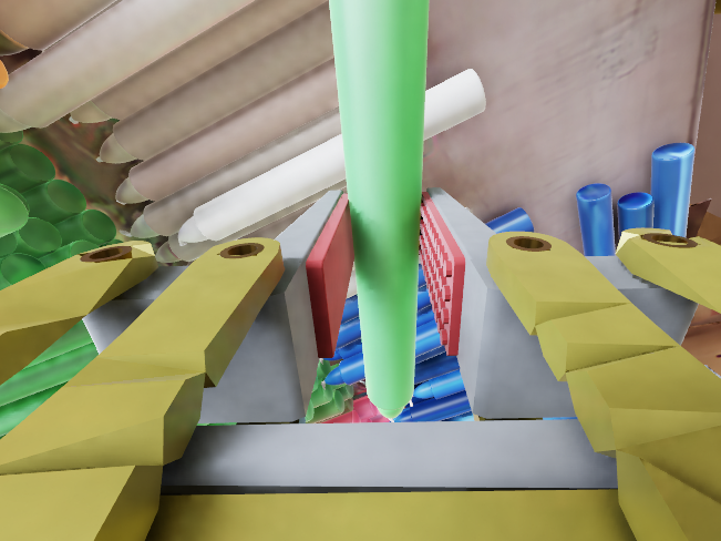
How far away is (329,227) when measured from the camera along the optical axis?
7.4 cm

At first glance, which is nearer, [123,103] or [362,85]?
[362,85]

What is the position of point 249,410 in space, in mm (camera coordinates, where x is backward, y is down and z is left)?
(-54, 22, 18)

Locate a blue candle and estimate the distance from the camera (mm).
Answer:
(353, 375), 296 mm

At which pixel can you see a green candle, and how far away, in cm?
(376, 174), 8.5 cm

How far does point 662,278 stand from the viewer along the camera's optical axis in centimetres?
3.7

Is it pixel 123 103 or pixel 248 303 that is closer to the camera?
pixel 248 303

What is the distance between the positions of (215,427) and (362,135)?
0.072 m

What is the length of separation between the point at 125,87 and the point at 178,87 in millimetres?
24

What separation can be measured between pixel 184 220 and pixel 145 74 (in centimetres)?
8.3

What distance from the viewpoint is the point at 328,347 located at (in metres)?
0.064

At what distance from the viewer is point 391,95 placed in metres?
0.073

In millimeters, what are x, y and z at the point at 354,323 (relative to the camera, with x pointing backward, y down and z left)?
(-286, 45, 4)

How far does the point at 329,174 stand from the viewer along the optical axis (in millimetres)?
184

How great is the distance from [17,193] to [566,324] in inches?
11.29

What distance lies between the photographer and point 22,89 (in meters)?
0.156

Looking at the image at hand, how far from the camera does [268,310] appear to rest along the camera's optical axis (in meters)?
0.045

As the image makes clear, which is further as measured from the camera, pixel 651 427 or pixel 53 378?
pixel 53 378

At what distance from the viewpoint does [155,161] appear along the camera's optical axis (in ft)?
0.653
